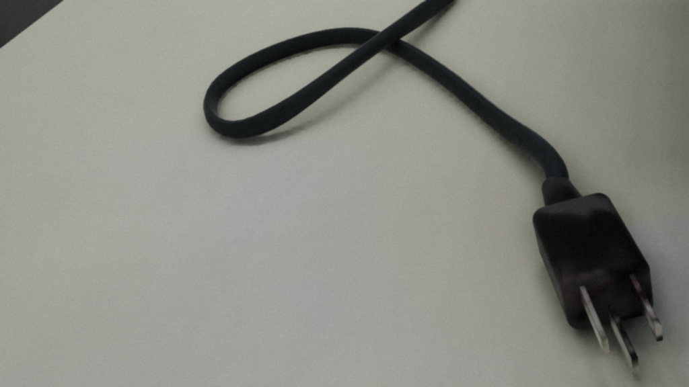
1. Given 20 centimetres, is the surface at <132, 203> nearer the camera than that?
no
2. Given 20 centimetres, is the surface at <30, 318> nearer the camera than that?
no
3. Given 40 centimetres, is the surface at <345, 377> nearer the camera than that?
yes
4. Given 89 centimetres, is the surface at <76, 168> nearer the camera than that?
yes
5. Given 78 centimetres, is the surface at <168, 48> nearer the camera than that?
yes
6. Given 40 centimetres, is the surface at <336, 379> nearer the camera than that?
yes
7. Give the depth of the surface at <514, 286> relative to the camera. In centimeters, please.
21.5 centimetres
